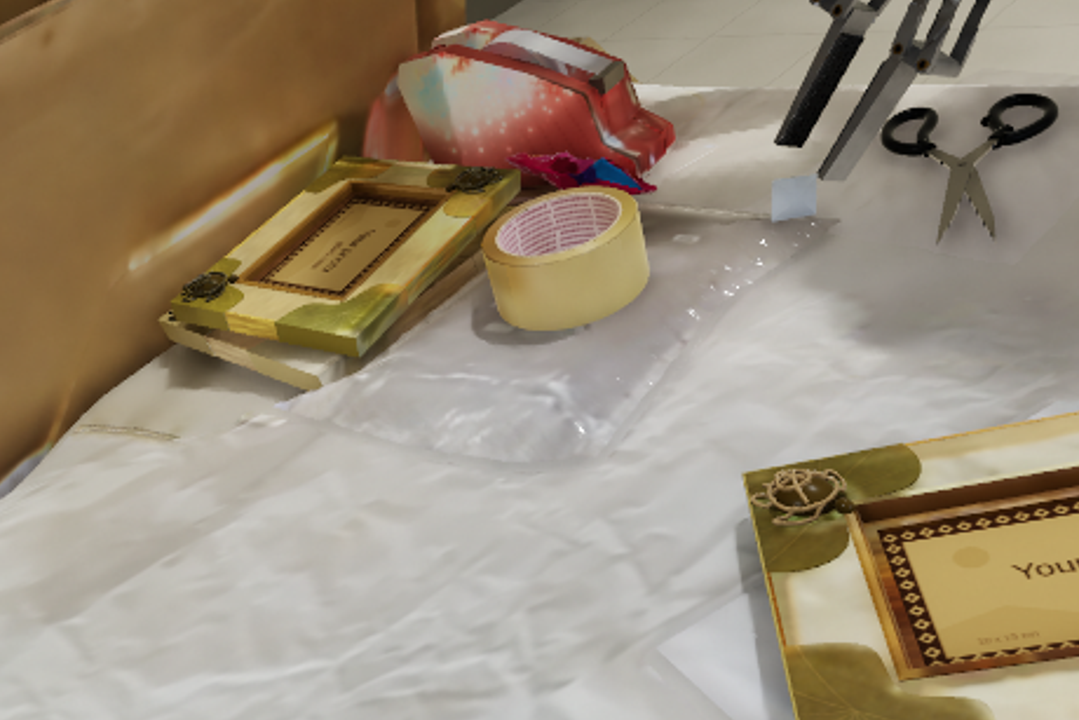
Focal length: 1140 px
The real width of the packing tape roll seen at (550, 266) is roughly 9.4 cm.
The 3D distance between the black handled scissors seen at (958, 186) and the packing tape roll seen at (550, 266) comes to 25.9 cm.
The depth of the black handled scissors seen at (958, 186) is 69.0 cm.
